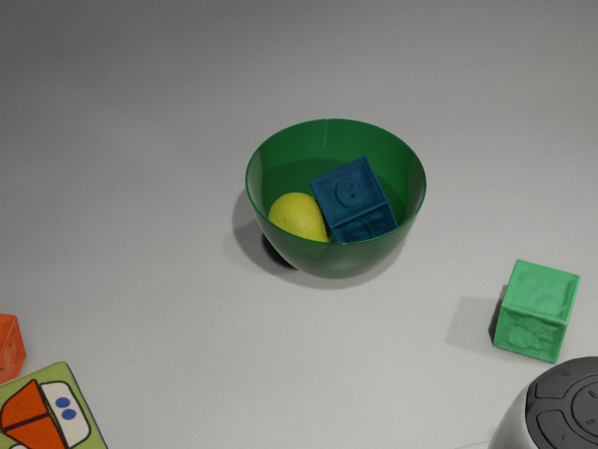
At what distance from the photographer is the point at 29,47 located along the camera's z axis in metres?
1.330

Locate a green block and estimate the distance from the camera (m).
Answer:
(544, 290), 1.051 m

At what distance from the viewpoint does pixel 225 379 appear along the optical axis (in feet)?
3.442

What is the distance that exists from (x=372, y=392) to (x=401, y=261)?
0.145m

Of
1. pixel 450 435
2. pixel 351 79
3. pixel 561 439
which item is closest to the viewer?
pixel 561 439

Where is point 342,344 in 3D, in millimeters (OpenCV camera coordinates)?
(36, 100, 1075)

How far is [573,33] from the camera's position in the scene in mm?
1358

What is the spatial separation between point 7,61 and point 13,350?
39.2 centimetres

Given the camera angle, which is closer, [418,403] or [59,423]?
[59,423]

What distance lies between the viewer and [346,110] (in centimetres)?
127.2

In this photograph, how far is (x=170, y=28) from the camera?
1.355 m

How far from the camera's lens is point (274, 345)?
1073mm

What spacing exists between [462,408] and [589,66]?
45.5cm

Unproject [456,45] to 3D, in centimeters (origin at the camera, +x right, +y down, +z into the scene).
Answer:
(16.4, -18.6, 134.2)

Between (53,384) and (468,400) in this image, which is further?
(468,400)

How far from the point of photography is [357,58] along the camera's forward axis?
4.348 ft

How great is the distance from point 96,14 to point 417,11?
1.124ft

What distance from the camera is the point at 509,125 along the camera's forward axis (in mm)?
1260
